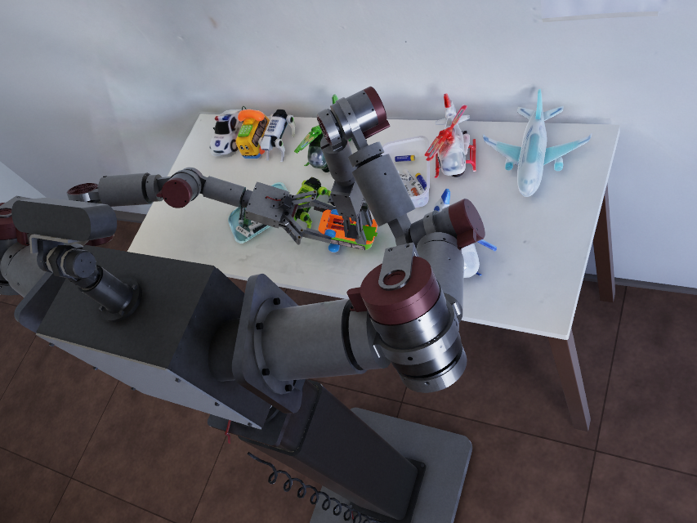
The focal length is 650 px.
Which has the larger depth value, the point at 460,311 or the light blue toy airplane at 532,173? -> the light blue toy airplane at 532,173
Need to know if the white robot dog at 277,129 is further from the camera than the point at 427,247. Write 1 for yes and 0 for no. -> 1
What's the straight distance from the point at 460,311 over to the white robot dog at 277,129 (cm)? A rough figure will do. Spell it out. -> ninety-seven centimetres
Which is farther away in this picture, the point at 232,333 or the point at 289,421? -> the point at 289,421
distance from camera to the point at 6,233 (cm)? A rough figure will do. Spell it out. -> one hundred seventeen centimetres
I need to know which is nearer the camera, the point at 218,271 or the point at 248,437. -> the point at 218,271
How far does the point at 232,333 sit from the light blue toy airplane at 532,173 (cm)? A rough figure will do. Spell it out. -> seventy-seven centimetres
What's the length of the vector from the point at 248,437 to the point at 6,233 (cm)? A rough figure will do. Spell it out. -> fifty-nine centimetres
